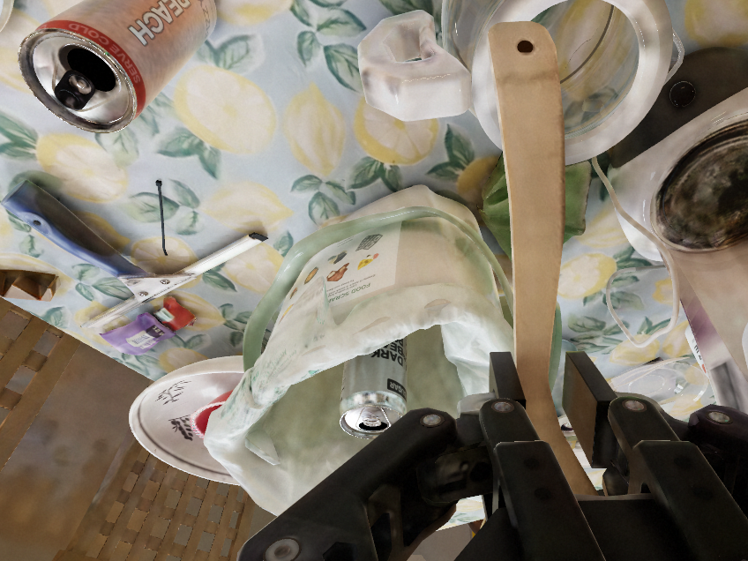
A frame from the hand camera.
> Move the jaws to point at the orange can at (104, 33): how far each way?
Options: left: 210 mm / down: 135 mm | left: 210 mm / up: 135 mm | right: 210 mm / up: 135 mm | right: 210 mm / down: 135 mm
left: 210 mm / up: 135 mm
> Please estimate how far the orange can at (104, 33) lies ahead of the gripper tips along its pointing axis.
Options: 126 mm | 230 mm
126 mm
